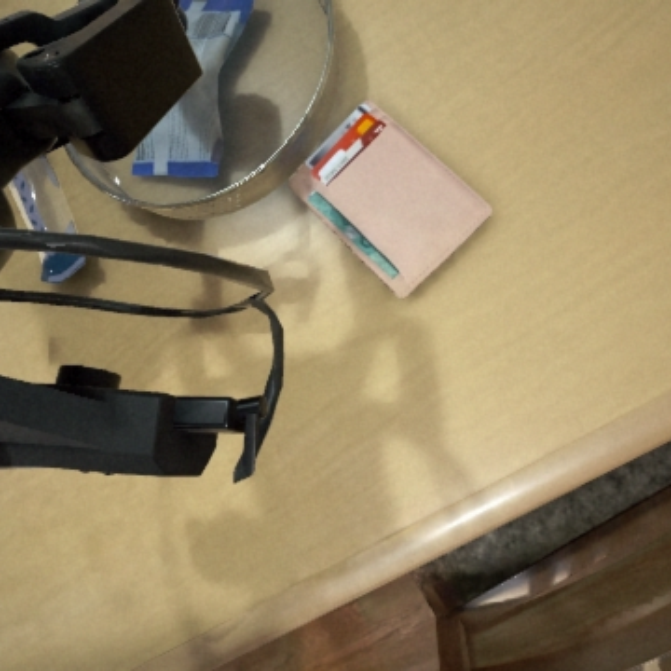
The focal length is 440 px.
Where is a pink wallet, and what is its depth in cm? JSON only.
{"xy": [399, 198], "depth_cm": 26.7}
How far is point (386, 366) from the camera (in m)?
0.271
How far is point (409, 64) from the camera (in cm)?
28.8
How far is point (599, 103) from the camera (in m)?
0.258
